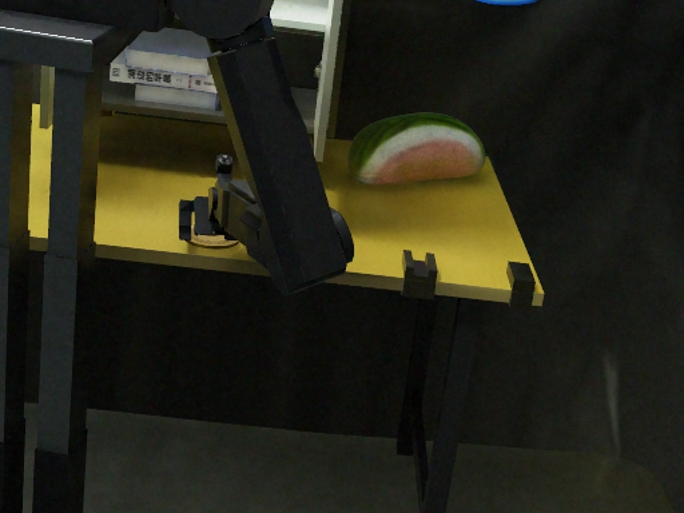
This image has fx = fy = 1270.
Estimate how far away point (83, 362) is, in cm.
178.5
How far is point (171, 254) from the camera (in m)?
2.15
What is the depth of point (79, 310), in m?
1.72
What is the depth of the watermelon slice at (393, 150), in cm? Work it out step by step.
True size: about 28.6 cm
Edge pixels: (347, 156), (479, 140)
Size in the image = sqrt((479 - 347)^2 + (156 - 140)^2) = 133 px
Distance = focal length * true size / size in the image = 1270 * 28.6 / 133 = 273.1 cm
